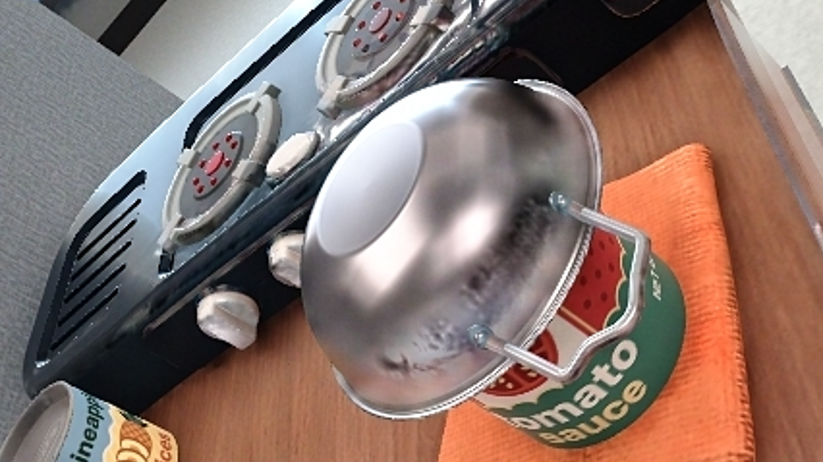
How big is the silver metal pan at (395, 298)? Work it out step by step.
Actual span ≈ 7.9 cm
Edges: (311, 326), (602, 183)
Apparent span = sqrt((602 - 311)^2 + (326 - 183)^2) = 324 px
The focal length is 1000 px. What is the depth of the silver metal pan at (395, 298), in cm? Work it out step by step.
Distance = focal length * actual span / apparent span = 1000 * 7.9 / 324 = 24.4 cm
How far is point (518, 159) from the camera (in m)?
0.23
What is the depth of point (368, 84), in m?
0.40
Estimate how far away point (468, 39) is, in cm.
36.2
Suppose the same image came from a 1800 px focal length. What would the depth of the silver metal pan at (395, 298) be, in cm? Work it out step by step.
Distance = focal length * actual span / apparent span = 1800 * 7.9 / 324 = 43.9 cm
